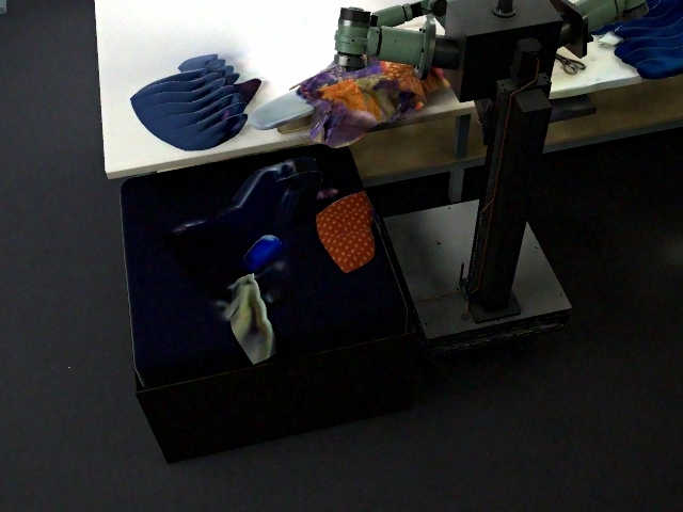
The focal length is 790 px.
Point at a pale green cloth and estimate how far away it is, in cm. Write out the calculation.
Pixel: (254, 338)
Edges: (231, 325), (266, 314)
Size in the image = √((266 − 231)² + (325 − 314)²) = 37 px
True size ≈ 11.5 cm
Depth = focal length × true size ÷ size in the image = 790 × 11.5 ÷ 37 = 245.5 cm
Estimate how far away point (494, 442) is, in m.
2.834
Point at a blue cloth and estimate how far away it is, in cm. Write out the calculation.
Pixel: (273, 244)
Edges: (246, 268), (277, 237)
Size in the image = √((277 − 246)² + (268 − 237)²) = 44 px
True size ≈ 15.3 cm
Depth = focal length × true size ÷ size in the image = 790 × 15.3 ÷ 44 = 274.7 cm
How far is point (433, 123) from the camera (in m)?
3.536
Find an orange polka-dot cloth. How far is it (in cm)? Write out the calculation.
Pixel: (356, 244)
Edges: (323, 246), (372, 221)
Size in the image = √((372 − 323)² + (246 − 221)²) = 55 px
True size ≈ 19.4 cm
Depth = focal length × true size ÷ size in the image = 790 × 19.4 ÷ 55 = 278.7 cm
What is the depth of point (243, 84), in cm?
285.5
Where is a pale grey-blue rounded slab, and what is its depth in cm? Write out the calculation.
Pixel: (274, 110)
Edges: (257, 130), (309, 105)
Size in the image = √((309 − 257)² + (130 − 105)²) = 58 px
True size ≈ 19.5 cm
Depth = focal length × true size ÷ size in the image = 790 × 19.5 ÷ 58 = 265.6 cm
